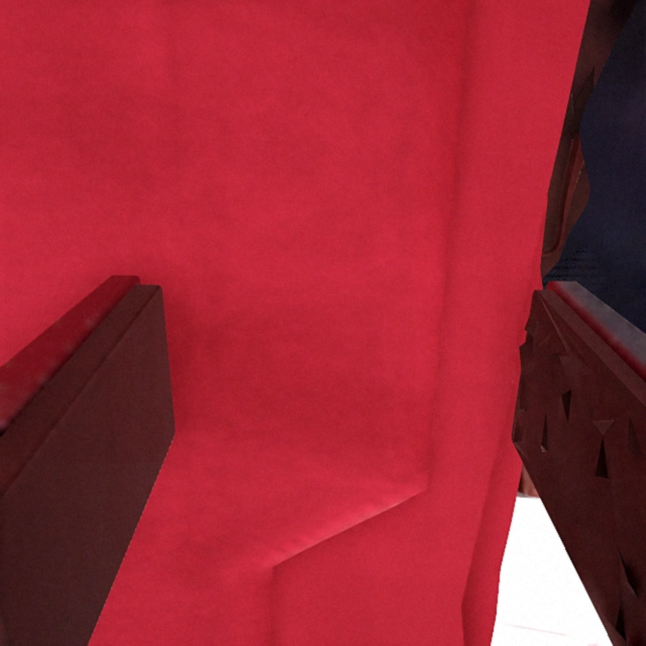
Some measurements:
The spot at (459, 236) vs the spot at (590, 560): how much deeper into the scene is the first?
(A) 0.07 meters
(B) 0.01 meters
(C) 0.04 meters
(D) 0.02 meters
=> (C) 0.04 meters
Of the spot at (93, 380) and the spot at (238, 284), which has the smaller depth?
(A) the spot at (93, 380)
(B) the spot at (238, 284)
=> (A) the spot at (93, 380)
what is distance between the spot at (296, 166) and the spot at (142, 201)
(in meters)
=> 0.02 meters
Depth to the spot at (142, 201), please.
(A) 0.03 meters
(B) 0.05 meters
(C) 0.02 meters
(D) 0.09 meters
=> (D) 0.09 meters
distance camera the spot at (172, 292)
(A) 0.03 meters
(B) 0.09 meters
(C) 0.15 meters
(D) 0.05 meters
=> (B) 0.09 meters
How far is the spot at (296, 166) from me, looking through this camera?
(A) 0.08 meters
(B) 0.05 meters
=> (A) 0.08 meters
How far apart, point to point, are the spot at (93, 380) and the spot at (590, 560)?
(A) 0.02 meters
(B) 0.05 meters
=> (B) 0.05 meters
